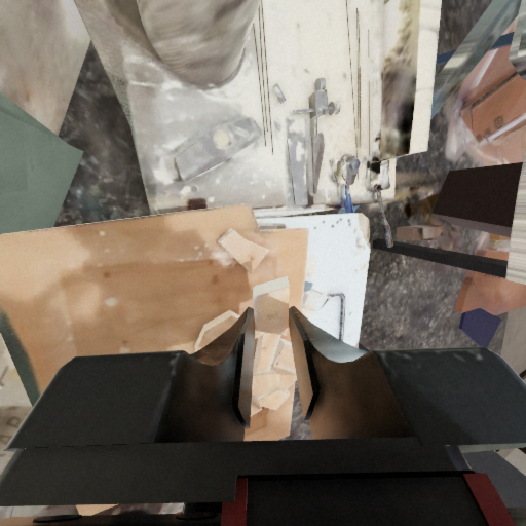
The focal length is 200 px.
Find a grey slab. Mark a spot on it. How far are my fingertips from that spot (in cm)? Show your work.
Where the fingertips would meet: pixel (270, 306), depth ~ 14.1 cm
Grey slab: pixel (192, 160), depth ~ 23.3 cm
Forward = object depth - fingertip depth = 23.3 - 14.1 = 9.2 cm
Right of the fingertips ~ -8.8 cm
Down from the fingertips ~ -15.0 cm
Distance = sqrt(forward**2 + right**2 + down**2) = sqrt(9.2**2 + (-8.8)**2 + (-15.0)**2) = 19.7 cm
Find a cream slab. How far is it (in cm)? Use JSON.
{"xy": [409, 58], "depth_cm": 26.7}
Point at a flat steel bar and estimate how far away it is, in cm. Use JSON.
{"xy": [298, 197], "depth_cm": 30.5}
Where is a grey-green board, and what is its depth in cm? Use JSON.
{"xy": [25, 117], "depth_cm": 43.2}
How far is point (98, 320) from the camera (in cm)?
17.2
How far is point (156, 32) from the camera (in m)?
0.18
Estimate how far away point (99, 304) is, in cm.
16.9
